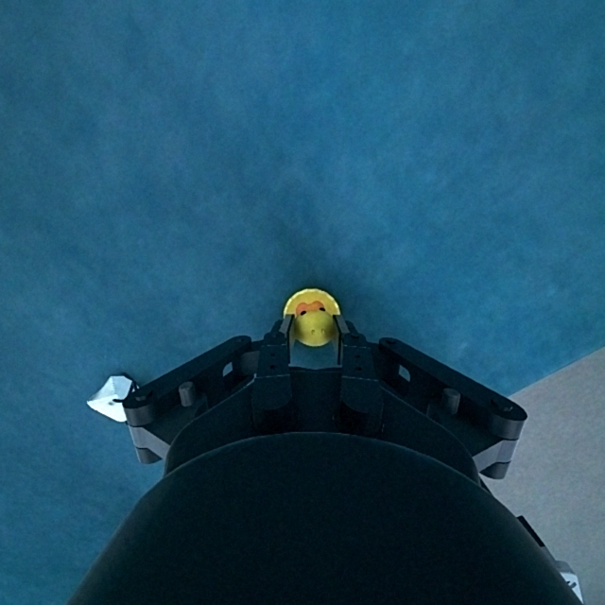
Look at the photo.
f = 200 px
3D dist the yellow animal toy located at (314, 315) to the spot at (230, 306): 0.090 m.
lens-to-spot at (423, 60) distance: 0.137 m.
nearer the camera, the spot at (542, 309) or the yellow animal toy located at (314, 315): The yellow animal toy located at (314, 315).
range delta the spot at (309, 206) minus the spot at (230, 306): -0.028 m.
